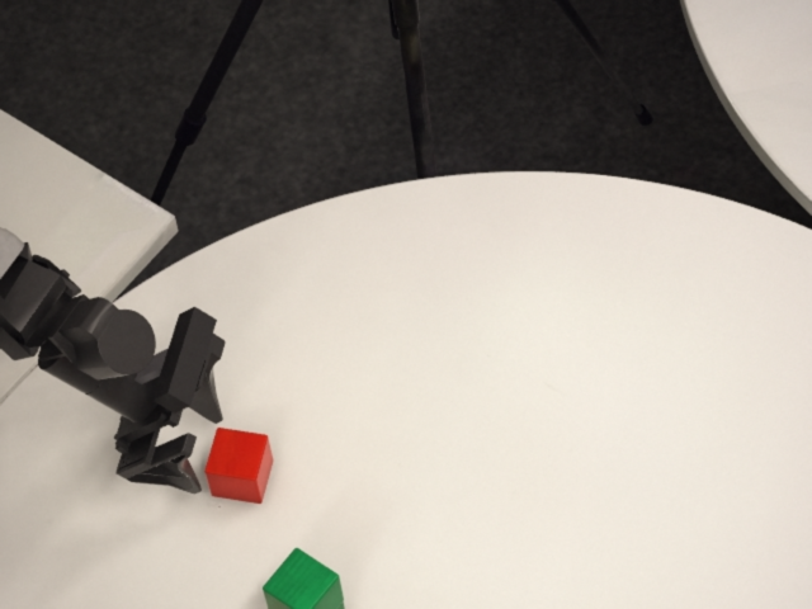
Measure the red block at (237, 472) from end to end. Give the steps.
Real size ≈ 6.7 cm
Edge pixels: (233, 499), (244, 431)
Apparent size = √((244 - 233)² + (499 - 431)²) = 69 px
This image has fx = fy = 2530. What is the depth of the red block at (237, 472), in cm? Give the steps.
Depth = focal length × real size / apparent size = 2530 × 6.7 / 69 = 245.7 cm
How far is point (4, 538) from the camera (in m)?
2.376
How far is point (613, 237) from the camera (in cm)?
251.8
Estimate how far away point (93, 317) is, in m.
2.171
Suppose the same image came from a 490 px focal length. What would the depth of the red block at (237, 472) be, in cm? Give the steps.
Depth = focal length × real size / apparent size = 490 × 6.7 / 69 = 47.6 cm
